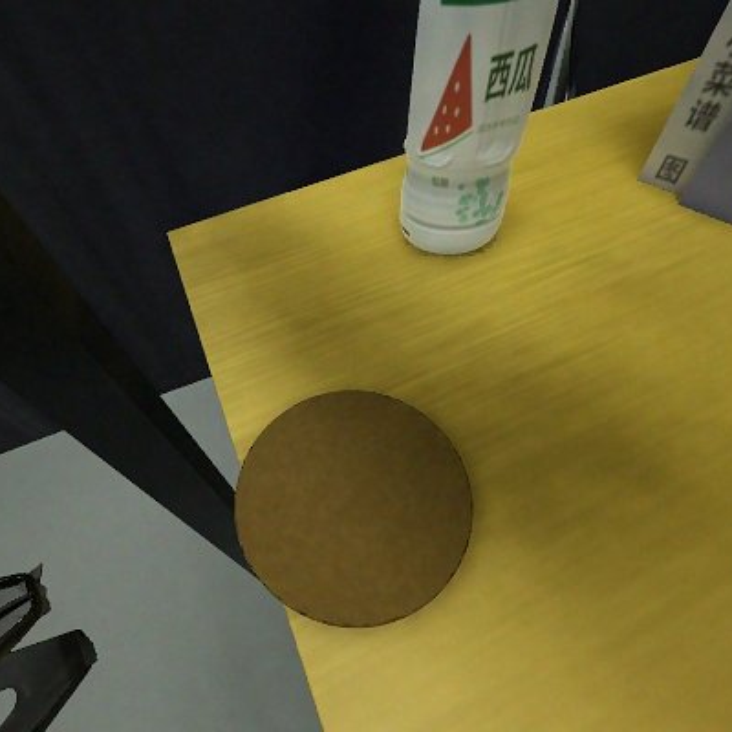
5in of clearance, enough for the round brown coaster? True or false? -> True
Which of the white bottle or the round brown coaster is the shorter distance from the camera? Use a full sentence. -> For the white bottle versus the round brown coaster, closer to the camera is the round brown coaster.
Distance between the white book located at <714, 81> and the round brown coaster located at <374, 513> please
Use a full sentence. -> From the white book located at <714, 81> to the round brown coaster located at <374, 513> it is 12.6in.
